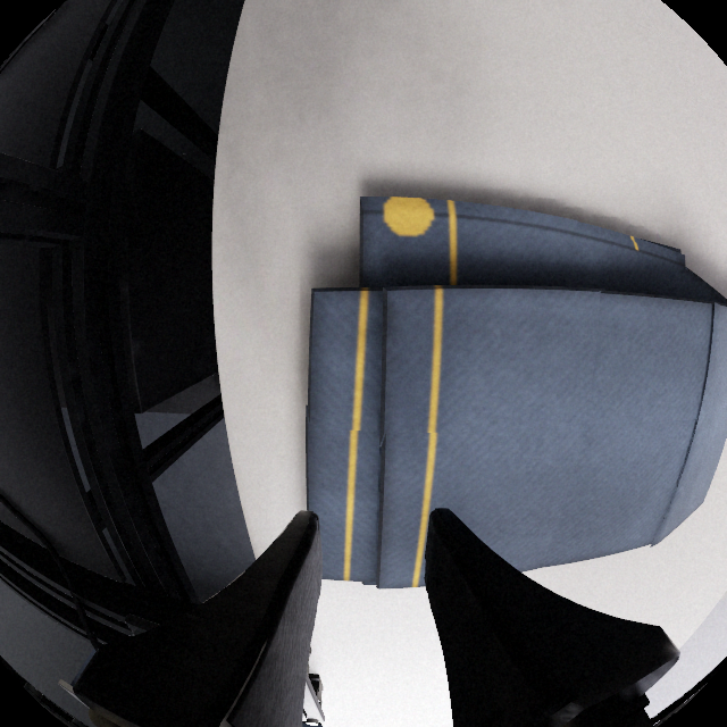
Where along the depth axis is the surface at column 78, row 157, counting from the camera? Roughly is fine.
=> 10 cm.
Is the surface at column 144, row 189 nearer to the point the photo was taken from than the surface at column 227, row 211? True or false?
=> False.
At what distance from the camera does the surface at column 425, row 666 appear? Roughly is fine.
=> 15 cm.
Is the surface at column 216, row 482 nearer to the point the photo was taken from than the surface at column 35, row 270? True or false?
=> False.
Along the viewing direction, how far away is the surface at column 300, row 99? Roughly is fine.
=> 9 cm.
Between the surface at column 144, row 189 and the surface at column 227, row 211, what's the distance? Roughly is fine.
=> 37 cm.
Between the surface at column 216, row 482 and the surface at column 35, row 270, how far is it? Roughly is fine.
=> 101 cm.
